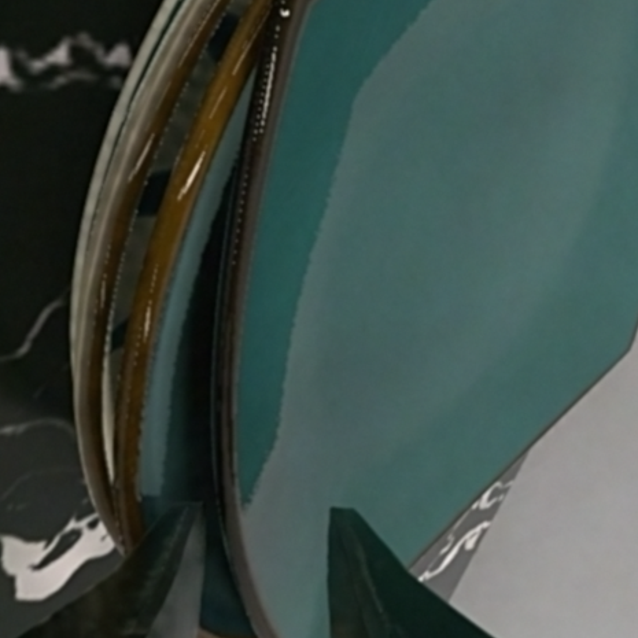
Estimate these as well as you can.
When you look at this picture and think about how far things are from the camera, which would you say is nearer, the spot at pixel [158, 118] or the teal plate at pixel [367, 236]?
The spot at pixel [158, 118] is closer to the camera.
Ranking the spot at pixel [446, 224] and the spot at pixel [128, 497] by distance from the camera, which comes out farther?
Probably the spot at pixel [446, 224].
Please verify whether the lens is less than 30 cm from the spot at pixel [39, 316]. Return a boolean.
True
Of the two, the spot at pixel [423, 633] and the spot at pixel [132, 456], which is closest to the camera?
The nearer one is the spot at pixel [423, 633].
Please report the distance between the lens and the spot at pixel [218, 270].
Roughly 13.0 cm from the viewpoint.
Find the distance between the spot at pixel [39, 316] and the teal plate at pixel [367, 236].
6.8 cm or so.
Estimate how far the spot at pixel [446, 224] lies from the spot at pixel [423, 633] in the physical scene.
It's about 10.7 cm.
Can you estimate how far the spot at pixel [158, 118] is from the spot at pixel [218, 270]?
I get 2.9 cm.
